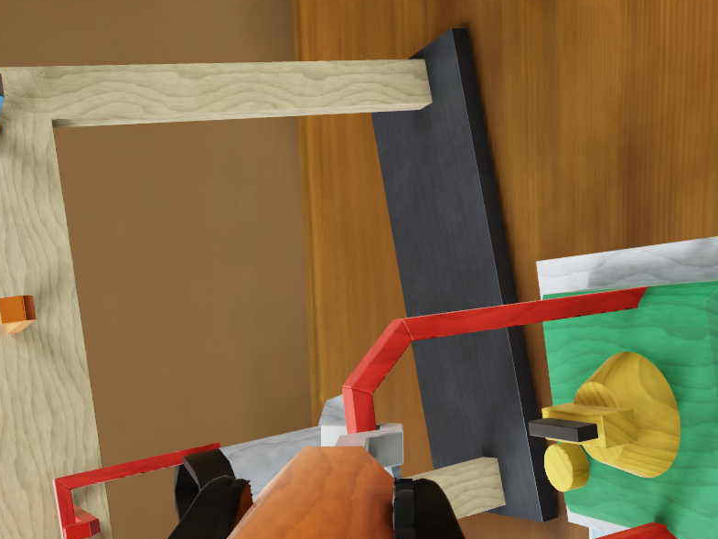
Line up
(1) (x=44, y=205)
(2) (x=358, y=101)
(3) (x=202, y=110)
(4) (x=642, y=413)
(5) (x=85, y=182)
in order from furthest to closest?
(5) (x=85, y=182) → (2) (x=358, y=101) → (3) (x=202, y=110) → (1) (x=44, y=205) → (4) (x=642, y=413)

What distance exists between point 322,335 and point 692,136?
15.26 inches

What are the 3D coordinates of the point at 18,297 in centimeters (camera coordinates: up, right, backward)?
(-1.0, -11.9, -32.6)

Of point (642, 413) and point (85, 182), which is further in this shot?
point (85, 182)

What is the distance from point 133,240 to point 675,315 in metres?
0.48

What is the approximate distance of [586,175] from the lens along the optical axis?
0.40 meters

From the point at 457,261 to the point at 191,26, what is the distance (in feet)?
0.90

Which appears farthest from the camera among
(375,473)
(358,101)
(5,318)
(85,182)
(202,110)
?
(85,182)

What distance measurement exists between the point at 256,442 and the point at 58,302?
106 mm

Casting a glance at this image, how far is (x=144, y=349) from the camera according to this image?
655 mm

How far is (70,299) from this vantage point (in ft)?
1.30

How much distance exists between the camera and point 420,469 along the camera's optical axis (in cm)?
57.6

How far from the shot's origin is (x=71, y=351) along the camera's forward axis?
0.39 meters

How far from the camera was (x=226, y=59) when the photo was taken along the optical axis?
0.65 meters

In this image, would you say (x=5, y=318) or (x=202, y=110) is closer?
(x=5, y=318)

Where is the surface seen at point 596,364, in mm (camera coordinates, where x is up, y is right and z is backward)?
(-25, 64, -245)

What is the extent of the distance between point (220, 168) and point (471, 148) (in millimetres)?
252

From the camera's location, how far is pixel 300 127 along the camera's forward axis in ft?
2.22

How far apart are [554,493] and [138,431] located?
1.081 feet

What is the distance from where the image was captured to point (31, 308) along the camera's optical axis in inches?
13.01

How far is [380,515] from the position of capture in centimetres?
9.6

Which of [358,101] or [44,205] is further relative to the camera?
[358,101]

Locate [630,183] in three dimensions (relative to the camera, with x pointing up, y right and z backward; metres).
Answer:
(0.036, 0.113, -0.379)
